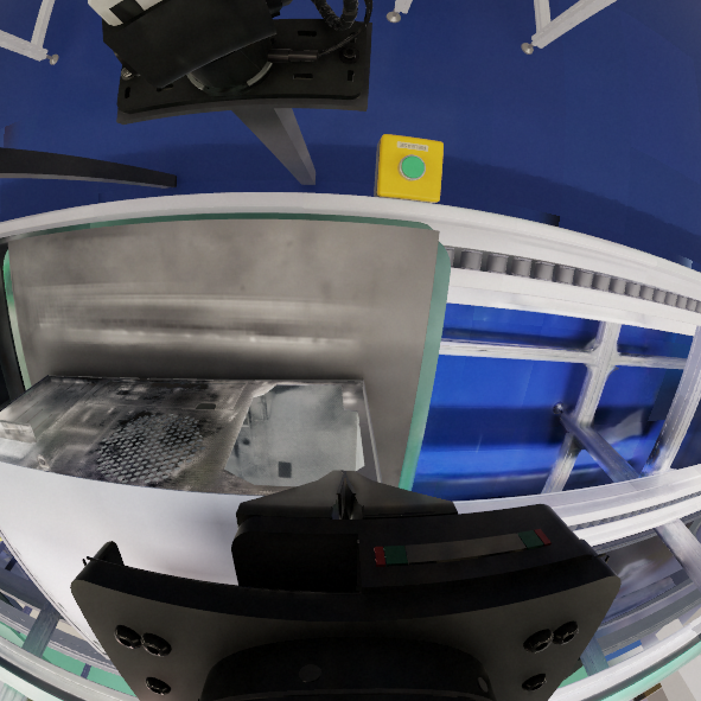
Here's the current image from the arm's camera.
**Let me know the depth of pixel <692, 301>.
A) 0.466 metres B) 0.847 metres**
A

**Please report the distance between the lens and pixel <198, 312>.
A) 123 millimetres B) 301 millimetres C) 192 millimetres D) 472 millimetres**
B

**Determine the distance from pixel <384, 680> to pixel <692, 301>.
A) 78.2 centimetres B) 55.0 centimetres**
A

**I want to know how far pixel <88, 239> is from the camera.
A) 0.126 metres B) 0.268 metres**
B

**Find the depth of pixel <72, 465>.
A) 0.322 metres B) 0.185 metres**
B

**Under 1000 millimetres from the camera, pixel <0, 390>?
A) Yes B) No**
A

